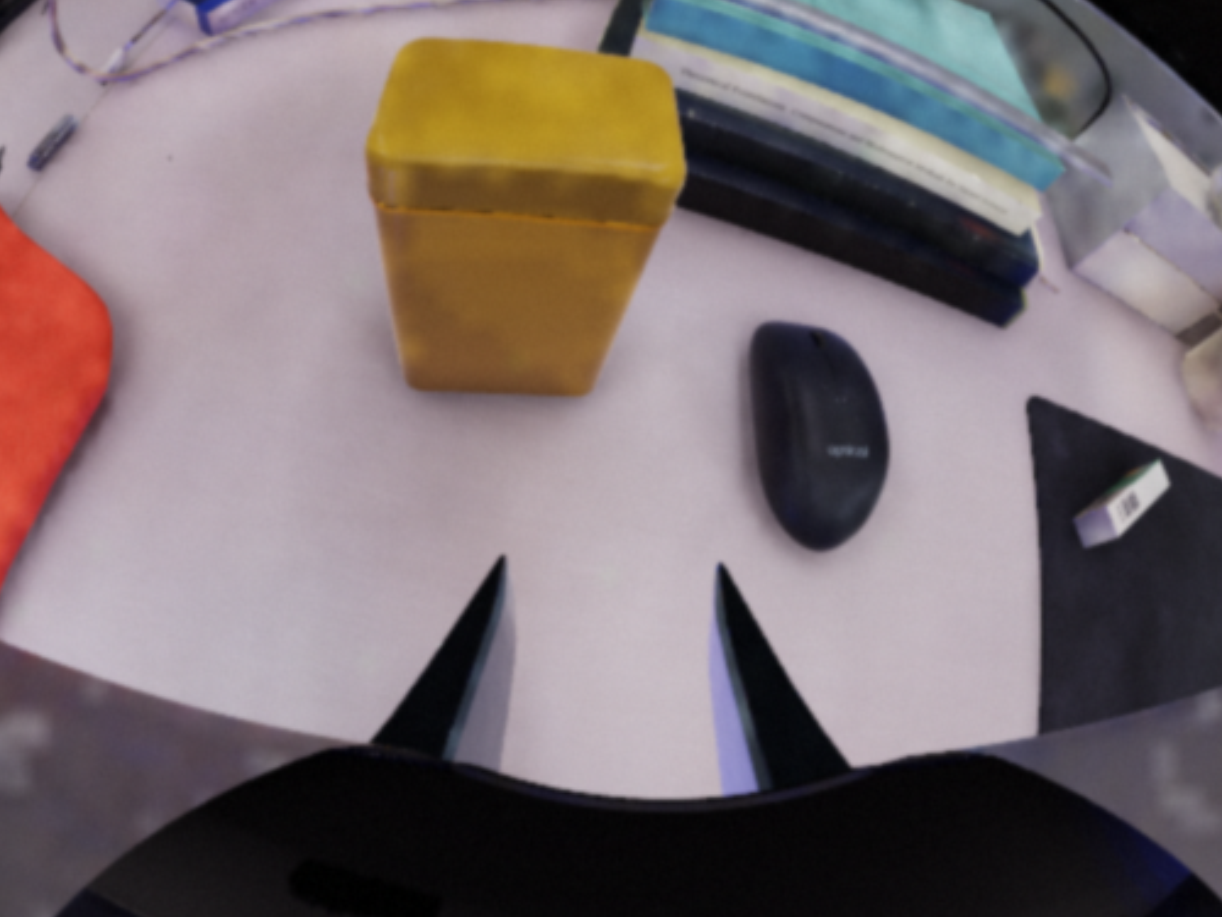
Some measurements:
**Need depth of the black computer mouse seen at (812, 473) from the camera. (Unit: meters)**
0.239 m.

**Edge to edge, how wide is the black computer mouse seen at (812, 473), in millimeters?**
58 mm wide.

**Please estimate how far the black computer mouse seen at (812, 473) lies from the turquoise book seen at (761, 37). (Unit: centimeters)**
My estimate is 20.3 cm.

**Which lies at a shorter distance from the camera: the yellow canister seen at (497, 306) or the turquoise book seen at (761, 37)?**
That would be the yellow canister.

